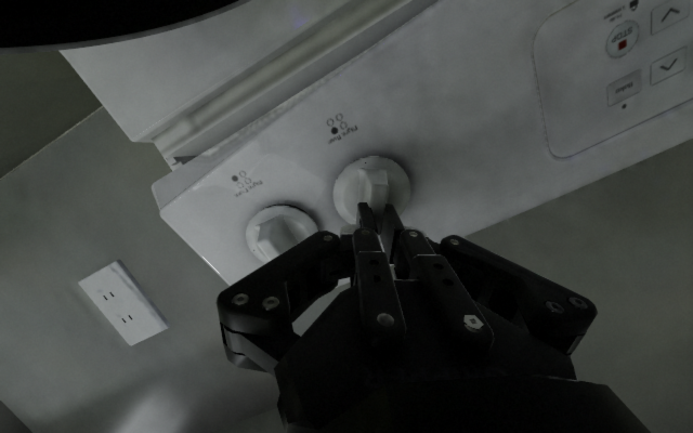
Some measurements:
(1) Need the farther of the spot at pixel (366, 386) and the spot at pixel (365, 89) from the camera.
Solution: the spot at pixel (365, 89)
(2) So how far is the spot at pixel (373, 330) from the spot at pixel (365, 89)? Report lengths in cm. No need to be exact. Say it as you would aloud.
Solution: fourteen centimetres
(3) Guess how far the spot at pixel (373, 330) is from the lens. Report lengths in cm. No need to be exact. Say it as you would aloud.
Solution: seven centimetres
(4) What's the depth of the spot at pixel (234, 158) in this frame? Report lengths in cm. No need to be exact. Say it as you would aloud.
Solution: eighteen centimetres
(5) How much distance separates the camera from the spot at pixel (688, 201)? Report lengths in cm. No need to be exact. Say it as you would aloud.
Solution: twenty-nine centimetres
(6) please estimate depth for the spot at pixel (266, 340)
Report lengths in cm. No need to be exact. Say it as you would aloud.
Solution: eight centimetres
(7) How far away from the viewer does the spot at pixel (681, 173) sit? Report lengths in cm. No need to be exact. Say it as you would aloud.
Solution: twenty-nine centimetres
